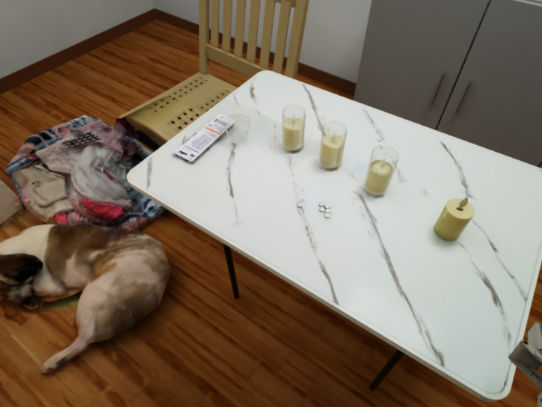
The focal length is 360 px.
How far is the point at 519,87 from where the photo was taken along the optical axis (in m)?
1.252

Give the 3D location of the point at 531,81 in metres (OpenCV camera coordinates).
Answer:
(0.879, -0.411, 1.220)

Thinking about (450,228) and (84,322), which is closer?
(450,228)

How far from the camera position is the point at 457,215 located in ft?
2.108

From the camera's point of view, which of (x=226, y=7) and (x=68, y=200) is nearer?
(x=226, y=7)

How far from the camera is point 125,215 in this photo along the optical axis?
60.26 inches

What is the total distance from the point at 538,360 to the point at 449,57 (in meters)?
1.213

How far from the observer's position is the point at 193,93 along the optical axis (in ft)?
5.233

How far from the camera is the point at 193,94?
1.588m

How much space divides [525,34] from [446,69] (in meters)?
0.266

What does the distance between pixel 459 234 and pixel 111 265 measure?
1.144m

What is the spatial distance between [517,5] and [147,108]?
135.6 cm

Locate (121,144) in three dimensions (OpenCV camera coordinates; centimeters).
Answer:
(-64.4, -25.7, 157.4)

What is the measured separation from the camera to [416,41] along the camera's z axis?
1369 millimetres

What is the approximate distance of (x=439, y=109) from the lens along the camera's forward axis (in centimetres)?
148.1

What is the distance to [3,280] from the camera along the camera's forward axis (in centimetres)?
129.6
